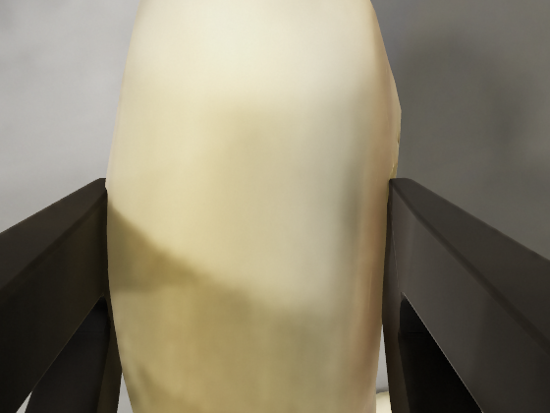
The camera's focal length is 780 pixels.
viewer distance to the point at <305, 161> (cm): 7.2
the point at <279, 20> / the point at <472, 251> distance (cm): 2.8
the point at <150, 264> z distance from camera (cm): 7.4
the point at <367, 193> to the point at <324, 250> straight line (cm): 1.0
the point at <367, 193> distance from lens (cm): 8.0
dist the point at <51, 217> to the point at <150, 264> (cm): 1.0
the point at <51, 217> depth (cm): 7.1
